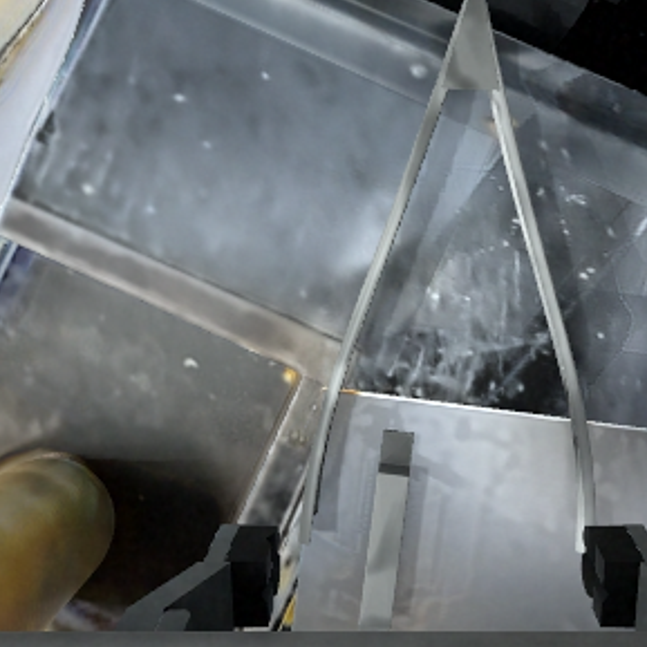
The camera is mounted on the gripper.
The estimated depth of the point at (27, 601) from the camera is 31.0 cm.
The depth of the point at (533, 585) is 34.7 cm.
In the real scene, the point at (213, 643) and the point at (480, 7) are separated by 27.7 cm, point to point.
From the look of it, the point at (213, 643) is 12.6 cm from the camera.
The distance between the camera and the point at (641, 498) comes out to 33.2 cm.
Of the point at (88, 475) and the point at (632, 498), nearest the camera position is the point at (632, 498).
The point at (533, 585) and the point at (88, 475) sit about 24.8 cm from each other.
